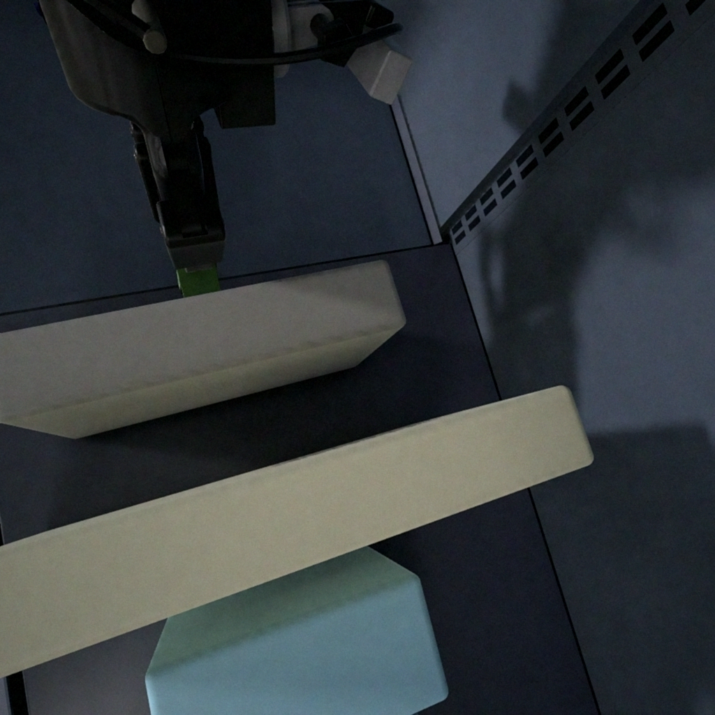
In this image, the depth of point [345, 319] is roughly 26.1cm.
From the lens, point [623, 710] is about 34.4cm away.
From the viewpoint of this photo, point [227, 616] is 23.5cm away.
Weighing point [201, 281] against point [395, 375] for camera distance, the nearer is point [201, 281].
The distance of point [395, 375] from point [623, 710] is about 28.2cm.
